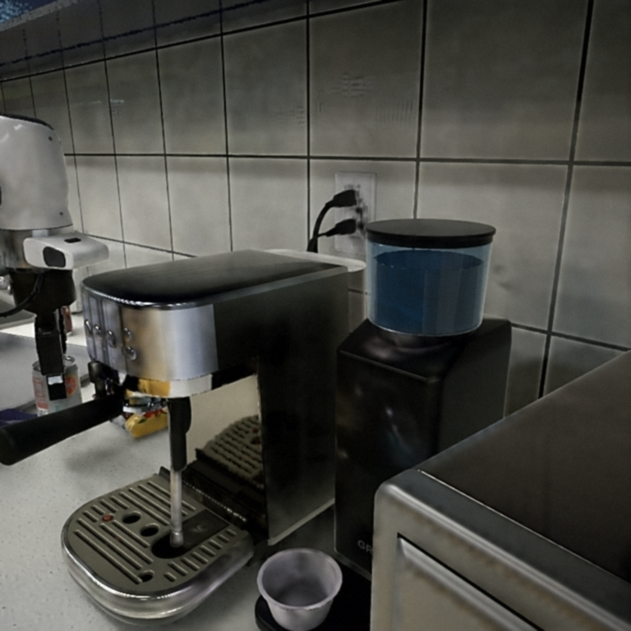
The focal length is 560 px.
Of the drip tray grid at (95, 559) and the portafilter at (18, 440), is the latter farther from the camera? Answer: no
The small grey bowl at (307, 591) — depth? In m, please. A rough figure will do. Answer: 0.53 m
Distance of the spot at pixel (202, 535) from the lens? In m, please. A rough figure will do. Answer: 0.56 m
What distance is the spot at pixel (56, 453) from the camera at? In m, please. A rough figure will do. Answer: 0.80 m
camera to the spot at pixel (476, 416) distance pls
In m, please. A rough figure will do. Answer: 0.53 m
camera to the spot at pixel (384, 241) distance pls
In m, please. A rough figure will do. Answer: 0.48 m
State how much farther from the camera the spot at pixel (238, 589) is than the spot at pixel (51, 415). In m, please. A rough figure will do. Answer: 0.09 m
Estimate, in the real 3D scene, the distance from the small grey bowl at (307, 591) to the drip tray grid at (95, 559). In m, please. A rough figure will do. Answer: 0.20 m
